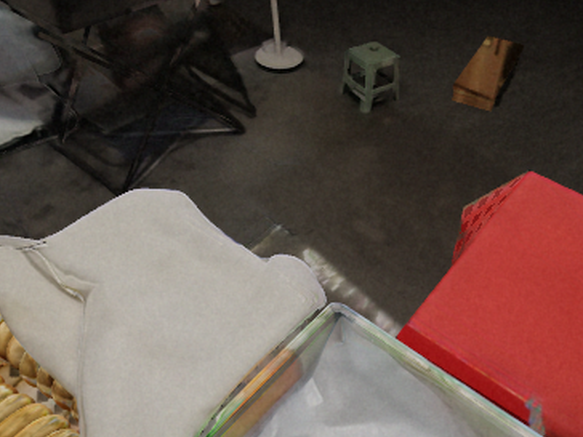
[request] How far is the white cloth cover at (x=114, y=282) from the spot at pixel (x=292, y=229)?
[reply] Roughly 136.3 centimeters.
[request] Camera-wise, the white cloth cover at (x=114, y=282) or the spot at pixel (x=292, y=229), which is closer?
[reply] The white cloth cover at (x=114, y=282).
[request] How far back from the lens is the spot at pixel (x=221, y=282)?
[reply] Roughly 72.0 centimeters.
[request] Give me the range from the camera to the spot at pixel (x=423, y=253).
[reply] Roughly 187.3 centimeters.
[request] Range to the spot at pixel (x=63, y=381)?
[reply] Roughly 62.1 centimeters.
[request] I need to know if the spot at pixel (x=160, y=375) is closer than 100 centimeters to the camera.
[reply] Yes.
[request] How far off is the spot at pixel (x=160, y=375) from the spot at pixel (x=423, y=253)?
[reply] Roughly 147.3 centimeters.
